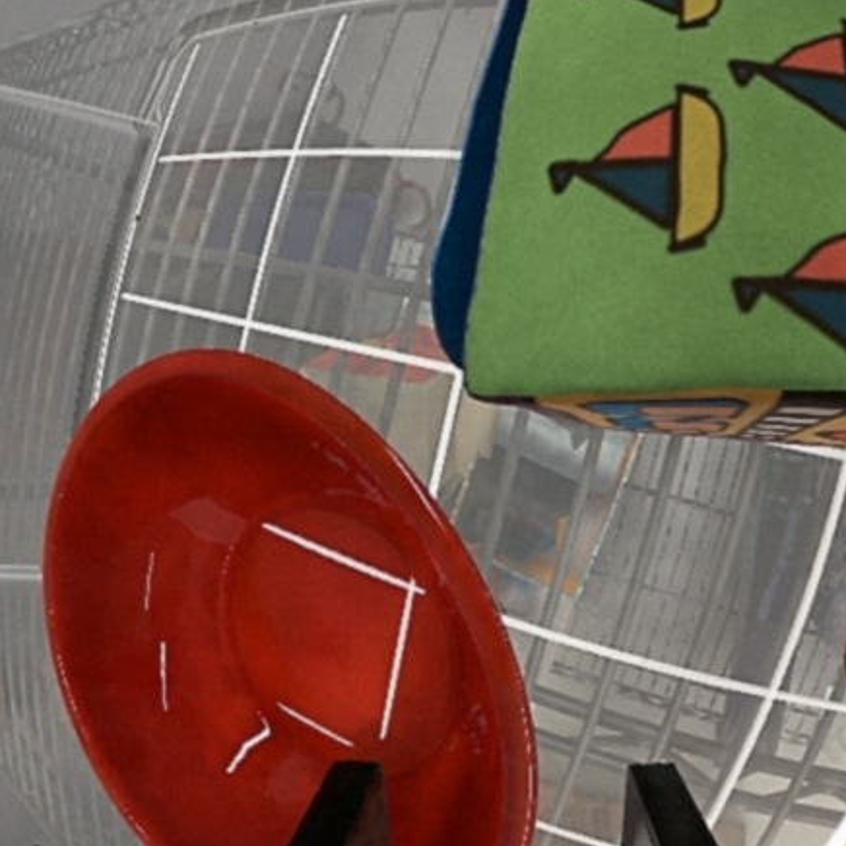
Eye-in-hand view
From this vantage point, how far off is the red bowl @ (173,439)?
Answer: Roughly 15.0 cm
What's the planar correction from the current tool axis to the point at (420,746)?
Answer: 2.4 cm left, 3.0 cm down
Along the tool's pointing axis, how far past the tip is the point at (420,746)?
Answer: Roughly 7.2 cm
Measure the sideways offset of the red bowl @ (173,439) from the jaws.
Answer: 9.2 cm left
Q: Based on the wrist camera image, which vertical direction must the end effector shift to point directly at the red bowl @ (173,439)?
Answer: Up
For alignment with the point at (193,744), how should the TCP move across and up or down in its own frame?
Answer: 10.2 cm left, 4.5 cm down
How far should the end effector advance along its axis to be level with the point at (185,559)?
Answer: Roughly 9.0 cm
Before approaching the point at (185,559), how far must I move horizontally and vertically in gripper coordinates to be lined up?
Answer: 10.3 cm left, 1.7 cm up
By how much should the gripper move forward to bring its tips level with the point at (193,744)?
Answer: Roughly 7.8 cm
